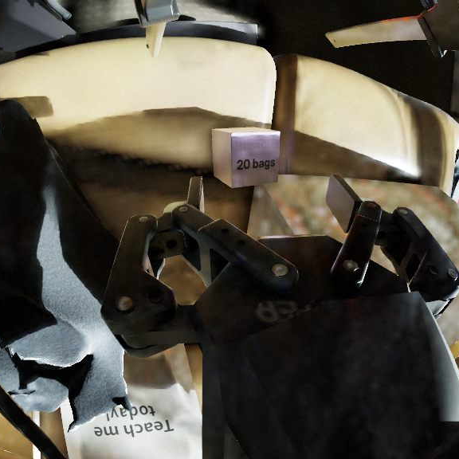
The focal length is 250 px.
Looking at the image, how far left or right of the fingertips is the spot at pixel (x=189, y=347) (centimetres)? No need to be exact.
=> Left: 9 cm
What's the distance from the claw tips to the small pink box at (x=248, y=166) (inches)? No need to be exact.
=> 3 in
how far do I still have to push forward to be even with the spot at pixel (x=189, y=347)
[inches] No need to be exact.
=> 3 in
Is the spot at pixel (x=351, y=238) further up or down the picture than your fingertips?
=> Down
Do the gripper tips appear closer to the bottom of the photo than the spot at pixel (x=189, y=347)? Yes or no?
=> No
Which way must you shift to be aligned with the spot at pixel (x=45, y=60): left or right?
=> Left
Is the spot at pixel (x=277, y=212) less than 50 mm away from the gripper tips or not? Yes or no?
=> No
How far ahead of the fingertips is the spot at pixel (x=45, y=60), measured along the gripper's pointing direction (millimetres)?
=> 107 mm
